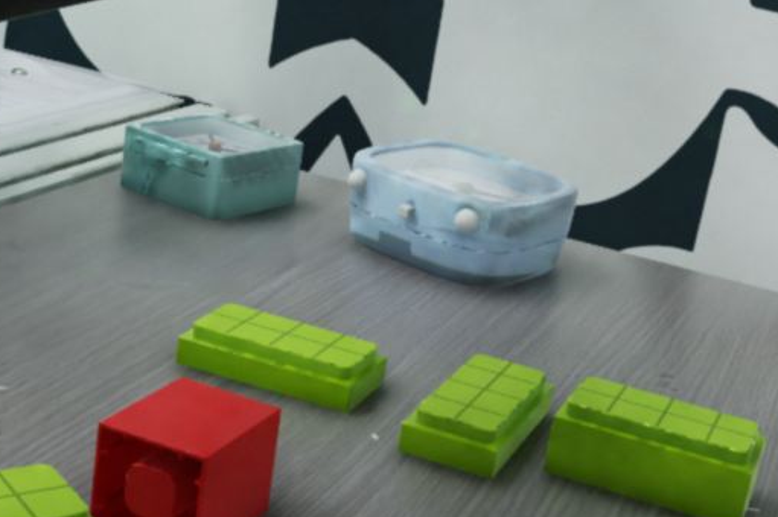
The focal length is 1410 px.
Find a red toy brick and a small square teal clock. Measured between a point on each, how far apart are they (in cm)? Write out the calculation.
Red toy brick: pixel (163, 446), depth ≈ 35.4 cm
Small square teal clock: pixel (223, 157), depth ≈ 62.6 cm
Offset across the image ≈ 9.8 cm
Depth offset = 62.6 - 35.4 = 27.2 cm
Distance = √(offset across the image² + depth offset²) = √(9.8² + 27.2²) = 28.9 cm
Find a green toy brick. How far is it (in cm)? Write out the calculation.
Location: (643, 450)
Edges: (554, 418), (756, 478)
Span in pixels = √((756 - 554)² + (478 - 418)²) = 211 px
True span ≈ 6.5 cm
Distance = focal length × true span / span in pixels = 1410 × 6.5 / 211 = 43.4 cm
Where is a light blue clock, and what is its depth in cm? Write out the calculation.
Location: (481, 225)
Edges: (348, 176), (563, 247)
Span in pixels = √((563 - 348)² + (247 - 176)²) = 226 px
True span ≈ 10.2 cm
Distance = focal length × true span / span in pixels = 1410 × 10.2 / 226 = 63.6 cm
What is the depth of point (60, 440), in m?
0.414
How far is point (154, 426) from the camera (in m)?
0.362
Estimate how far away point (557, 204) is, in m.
0.627
